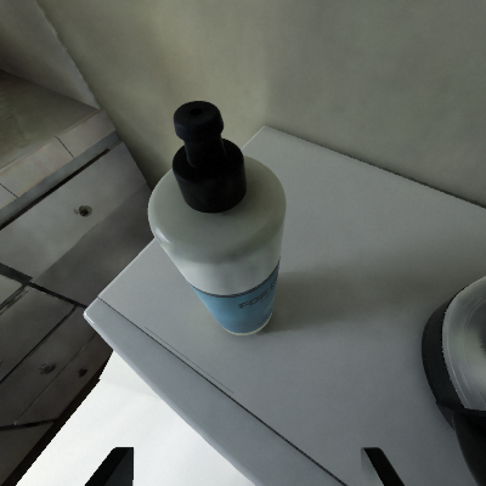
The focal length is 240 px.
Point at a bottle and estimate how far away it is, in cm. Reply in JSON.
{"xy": [247, 278], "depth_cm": 11.3}
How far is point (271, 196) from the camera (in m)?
0.102
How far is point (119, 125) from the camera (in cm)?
66.0
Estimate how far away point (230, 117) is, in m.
0.441
